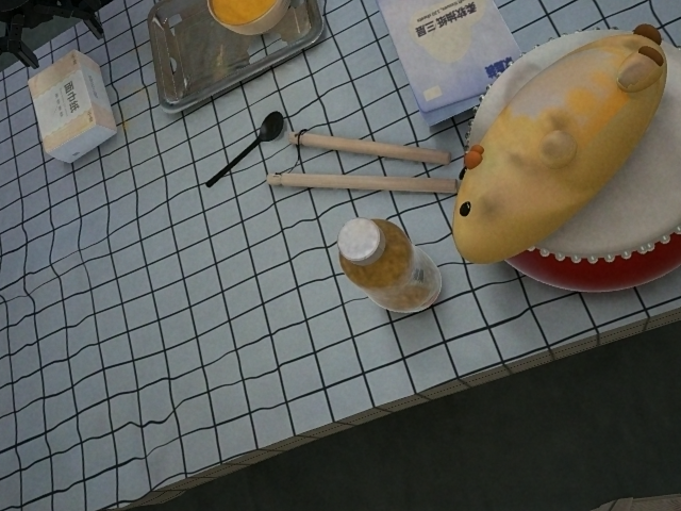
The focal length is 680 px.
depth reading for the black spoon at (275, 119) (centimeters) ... 87.5
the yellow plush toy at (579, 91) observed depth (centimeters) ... 49.4
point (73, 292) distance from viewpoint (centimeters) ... 92.9
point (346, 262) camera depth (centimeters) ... 62.5
